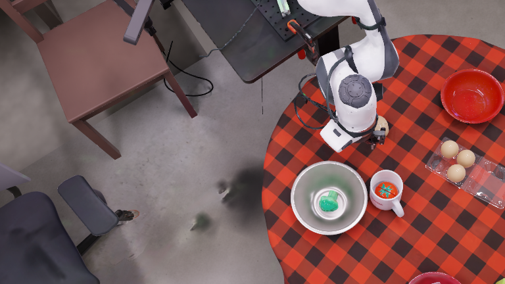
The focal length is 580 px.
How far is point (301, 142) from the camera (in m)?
1.655
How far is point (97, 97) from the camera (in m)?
2.168
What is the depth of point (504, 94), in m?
1.602
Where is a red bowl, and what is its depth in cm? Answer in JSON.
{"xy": [473, 95], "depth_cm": 161.4}
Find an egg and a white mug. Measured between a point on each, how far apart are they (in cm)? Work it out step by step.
Egg: pixel (457, 171), depth: about 148.2 cm
White mug: pixel (396, 200), depth: about 146.2 cm
Difference across the image: about 17.8 cm
Depth difference = 148.2 - 146.2 = 2.0 cm
Straight-line distance = sqrt(difference across the image^2 + depth difference^2) = sqrt(17.8^2 + 2.0^2) = 17.9 cm
